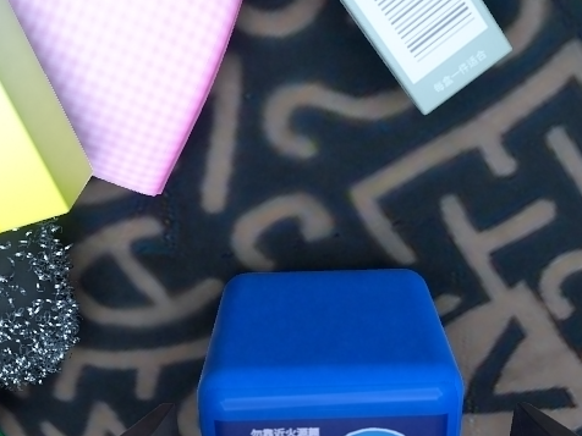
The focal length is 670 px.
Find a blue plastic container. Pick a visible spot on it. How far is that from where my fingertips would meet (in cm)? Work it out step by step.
Where the fingertips would meet: pixel (344, 424), depth ≈ 15.4 cm
Blue plastic container: pixel (323, 426), depth ≈ 12.8 cm
Ahead = object depth - fingertip depth = 12.8 - 15.4 = -2.6 cm
Right of the fingertips ≈ -0.5 cm
Down from the fingertips ≈ -0.6 cm
Distance = sqrt(ahead^2 + right^2 + down^2) = sqrt((-2.6)^2 + (-0.5)^2 + (-0.6)^2) = 2.7 cm
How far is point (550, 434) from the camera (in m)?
0.130
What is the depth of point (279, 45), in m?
0.154
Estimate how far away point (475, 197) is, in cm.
17.0
